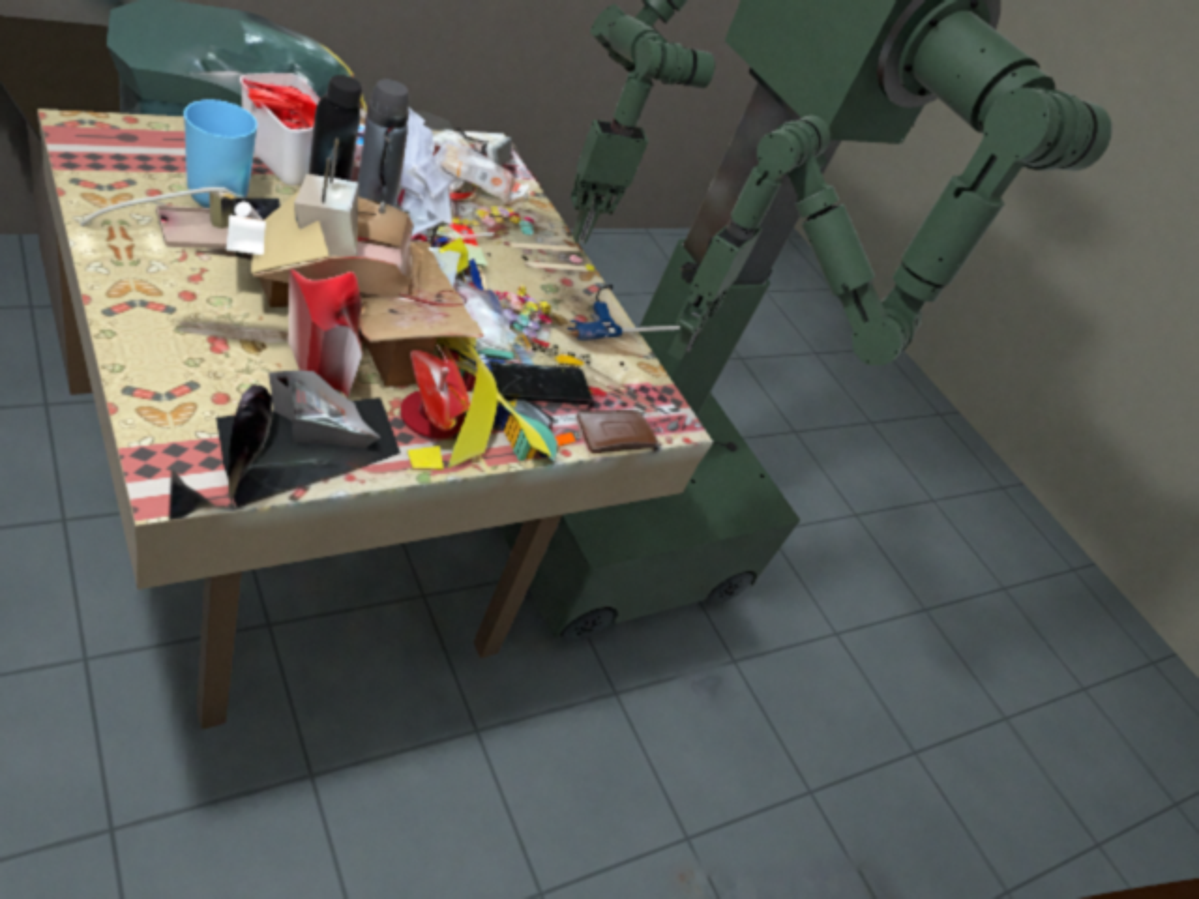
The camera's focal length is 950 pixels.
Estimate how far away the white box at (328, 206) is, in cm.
141.1
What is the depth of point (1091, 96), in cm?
278.4
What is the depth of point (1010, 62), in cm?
121.5
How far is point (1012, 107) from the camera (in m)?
1.18
